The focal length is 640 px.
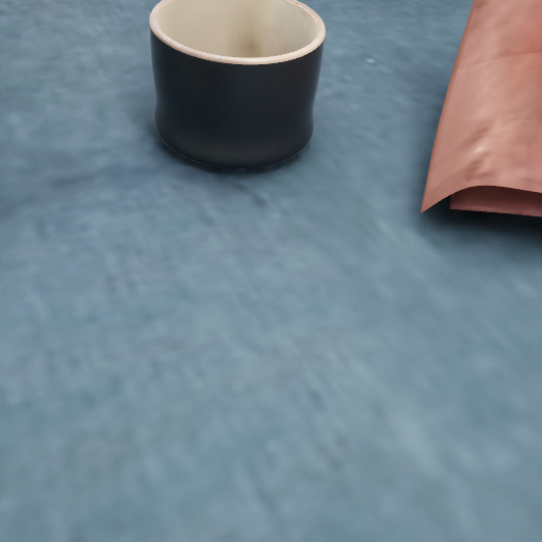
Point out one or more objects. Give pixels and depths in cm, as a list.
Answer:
- small black cup (265,62): 19.2 cm

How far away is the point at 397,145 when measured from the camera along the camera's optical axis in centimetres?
24.0

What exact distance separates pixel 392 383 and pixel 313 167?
0.093 m

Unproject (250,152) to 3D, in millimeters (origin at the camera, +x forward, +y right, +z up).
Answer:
(212, -7, 39)

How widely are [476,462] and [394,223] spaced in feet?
0.280

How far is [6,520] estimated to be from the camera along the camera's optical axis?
5.02 inches

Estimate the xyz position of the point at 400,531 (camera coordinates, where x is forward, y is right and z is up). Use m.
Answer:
(0.132, 0.027, -0.054)

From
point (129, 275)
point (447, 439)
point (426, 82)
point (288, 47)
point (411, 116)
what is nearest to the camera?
point (447, 439)

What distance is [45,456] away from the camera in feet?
0.453

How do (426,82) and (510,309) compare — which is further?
(426,82)

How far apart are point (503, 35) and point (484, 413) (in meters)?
0.135

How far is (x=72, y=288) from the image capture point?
17.5 cm

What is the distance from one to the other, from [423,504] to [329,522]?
2.1 centimetres

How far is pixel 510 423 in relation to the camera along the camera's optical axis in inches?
6.06

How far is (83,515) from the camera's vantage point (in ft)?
0.424

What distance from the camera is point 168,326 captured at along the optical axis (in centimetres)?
16.8

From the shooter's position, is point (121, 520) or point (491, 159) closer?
point (121, 520)

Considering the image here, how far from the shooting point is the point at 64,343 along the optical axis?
16.1 centimetres
